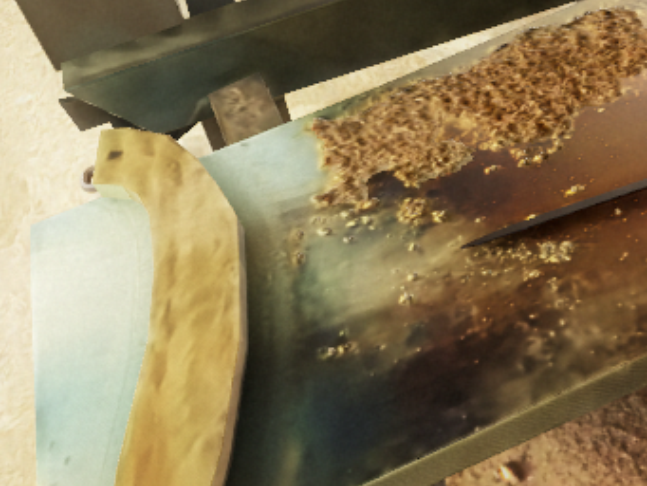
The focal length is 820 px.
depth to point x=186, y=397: 0.485 m
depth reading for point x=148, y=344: 0.518 m
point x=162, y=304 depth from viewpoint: 0.535 m
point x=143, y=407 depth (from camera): 0.490 m
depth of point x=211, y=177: 0.599 m
